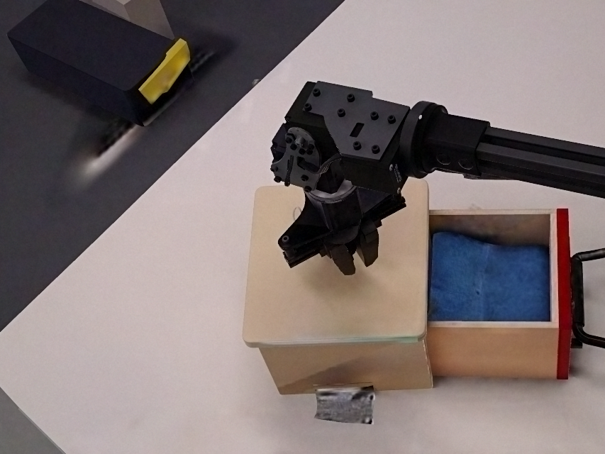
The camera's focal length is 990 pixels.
Between the spot at pixel [142, 415] and the spot at pixel [436, 153], which is further from where the shot was taken? Format: JSON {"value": "spot at pixel [142, 415]"}
Judging by depth only, is the drawer at pixel [469, 345] nearer to the viewer than the spot at pixel [547, 62]? Format: JSON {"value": true}
Say which is more distant from the camera: the spot at pixel [418, 318] or the spot at pixel [327, 152]. Format: JSON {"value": "spot at pixel [418, 318]"}
How far from the drawer at pixel [469, 345] is the spot at pixel [58, 398]? I need it in centimetres. Format: JSON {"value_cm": 37.8}
How far from the camera would you say the spot at pixel [58, 398] is? I need it in centimetres. Format: JSON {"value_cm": 90.6}
Distance of the spot at pixel [175, 211] from the lens? I need it in centimetres. Format: JSON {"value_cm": 100.3}
Taking depth into account, what's the distance between the spot at pixel [547, 62] and the spot at pixel [436, 153]? I need it in centimetres. Format: JSON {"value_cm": 49.1}
Let me check the distance from the spot at pixel [418, 318] to the spot at pixel [175, 211]. I need it in centimetres. Format: JSON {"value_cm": 33.4}
